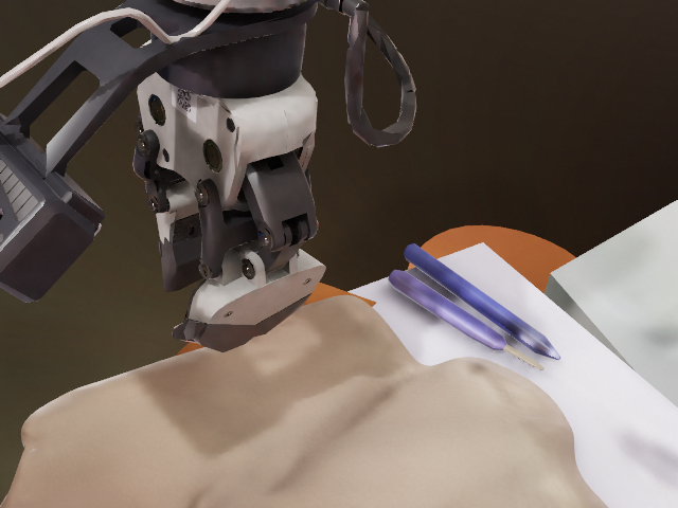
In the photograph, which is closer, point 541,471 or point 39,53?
point 39,53

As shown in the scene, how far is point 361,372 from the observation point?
1.669ft

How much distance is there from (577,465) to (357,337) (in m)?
0.122

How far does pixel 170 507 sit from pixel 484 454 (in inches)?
5.53

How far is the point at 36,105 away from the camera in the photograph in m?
0.351

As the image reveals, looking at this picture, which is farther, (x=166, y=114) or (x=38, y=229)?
(x=166, y=114)

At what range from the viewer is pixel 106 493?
1.446ft

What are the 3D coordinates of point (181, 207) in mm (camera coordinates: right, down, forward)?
(-67, -20, 453)

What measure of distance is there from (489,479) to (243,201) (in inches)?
6.50

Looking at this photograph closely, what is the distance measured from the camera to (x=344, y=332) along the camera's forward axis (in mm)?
528

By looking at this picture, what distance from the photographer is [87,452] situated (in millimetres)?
456

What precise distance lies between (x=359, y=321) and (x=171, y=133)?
0.165 m

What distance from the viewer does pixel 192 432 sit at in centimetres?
47.0

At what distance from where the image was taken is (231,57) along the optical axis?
0.369 metres

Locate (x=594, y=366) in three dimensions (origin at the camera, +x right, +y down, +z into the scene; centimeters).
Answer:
(12.9, 5.7, 53.3)

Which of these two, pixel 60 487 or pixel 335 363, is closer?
pixel 60 487

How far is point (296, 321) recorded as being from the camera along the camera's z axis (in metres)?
0.532
